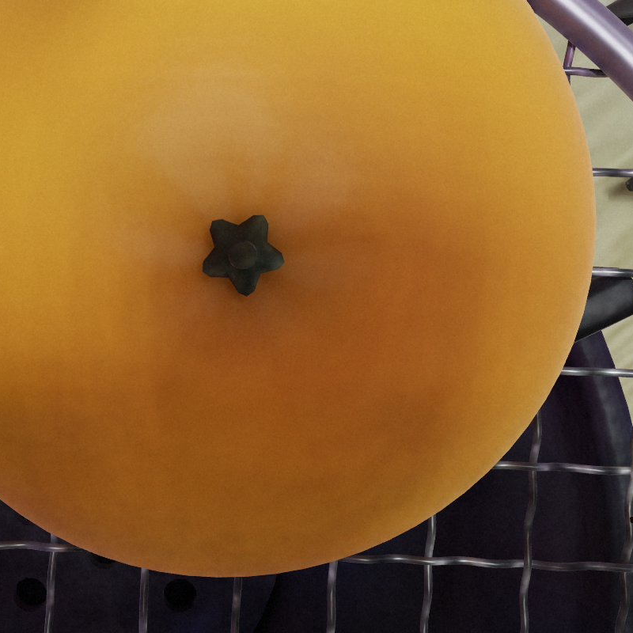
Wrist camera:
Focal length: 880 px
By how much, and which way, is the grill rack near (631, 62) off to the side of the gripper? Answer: right 0.058 m
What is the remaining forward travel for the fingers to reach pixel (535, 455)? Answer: approx. 0.026 m
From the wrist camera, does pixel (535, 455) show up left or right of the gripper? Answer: right
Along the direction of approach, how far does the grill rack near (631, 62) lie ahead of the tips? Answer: approx. 0.053 m
